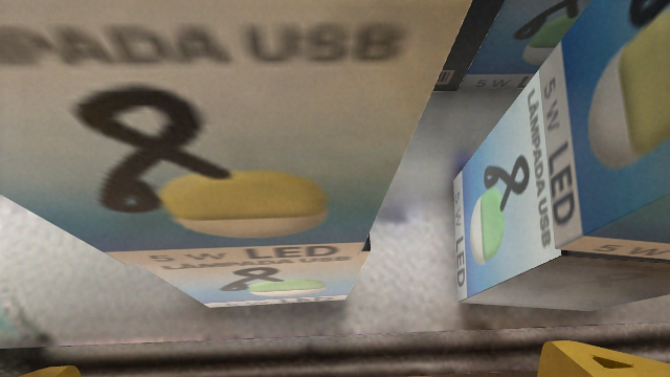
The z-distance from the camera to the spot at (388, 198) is 231 mm.
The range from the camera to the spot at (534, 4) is 196 mm.
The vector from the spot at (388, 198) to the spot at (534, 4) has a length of 104 mm.
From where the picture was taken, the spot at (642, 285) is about 155 mm away.
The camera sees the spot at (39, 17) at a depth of 37 mm.
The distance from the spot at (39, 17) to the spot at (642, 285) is 177 mm.
